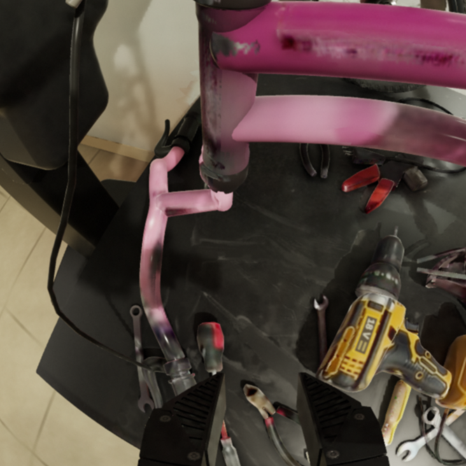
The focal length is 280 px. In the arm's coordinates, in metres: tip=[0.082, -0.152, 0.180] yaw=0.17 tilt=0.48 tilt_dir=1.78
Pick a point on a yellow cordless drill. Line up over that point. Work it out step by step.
Yellow cordless drill: at (368, 339)
Going straight down, the gripper lands at: (262, 374)
Offset right in the picture ≈ 0.111 m
Offset up in the picture ≈ 0.032 m
Picture right, in the arm's axes = (cos(yaw), sin(yaw)) = (cos(0.17), sin(0.17)) = (0.986, 0.169)
Picture up, in the arm's axes = (-sin(yaw), cos(yaw)) = (-0.169, 0.986)
Move = offset right × picture right + offset up × picture up = 0.111 × (0.986, 0.169) + 0.032 × (-0.169, 0.986) = (0.104, 0.050) m
Target = tip + move = (0.082, -0.152) + (0.104, 0.050) = (0.186, -0.102) m
Distance to move = √(0.104² + 0.050²) = 0.115 m
Lined up before the move (within 0.02 m)? 0.115 ≥ 0.02, so no
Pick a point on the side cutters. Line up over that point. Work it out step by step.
Side cutters: at (250, 390)
Going straight down, the gripper lands at: (262, 374)
Offset right in the picture ≈ -0.014 m
Offset up in the picture ≈ -0.020 m
Picture right, in the arm's axes = (cos(yaw), sin(yaw)) = (cos(0.17), sin(0.17)) = (0.986, 0.169)
Picture up, in the arm's axes = (-sin(yaw), cos(yaw)) = (-0.169, 0.986)
Move = offset right × picture right + offset up × picture up = -0.014 × (0.986, 0.169) + (-0.020) × (-0.169, 0.986) = (-0.010, -0.022) m
Target = tip + move = (0.082, -0.152) + (-0.010, -0.022) = (0.072, -0.174) m
Distance to move = √((-0.010)² + (-0.022)²) = 0.024 m
Lined up before the move (within 0.02 m)? 0.024 ≥ 0.02, so no
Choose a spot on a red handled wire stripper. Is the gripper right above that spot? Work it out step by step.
Red handled wire stripper: at (392, 174)
Going straight down, the gripper lands at: (262, 374)
Offset right in the picture ≈ 0.217 m
Offset up in the picture ≈ 0.281 m
Picture right, in the arm's axes = (cos(yaw), sin(yaw)) = (cos(0.17), sin(0.17)) = (0.986, 0.169)
Picture up, in the arm's axes = (-sin(yaw), cos(yaw)) = (-0.169, 0.986)
Move = offset right × picture right + offset up × picture up = 0.217 × (0.986, 0.169) + 0.281 × (-0.169, 0.986) = (0.166, 0.314) m
Target = tip + move = (0.082, -0.152) + (0.166, 0.314) = (0.248, 0.162) m
Distance to move = √(0.166² + 0.314²) = 0.355 m
Lined up (within 0.02 m)? 0.355 ≥ 0.02, so no
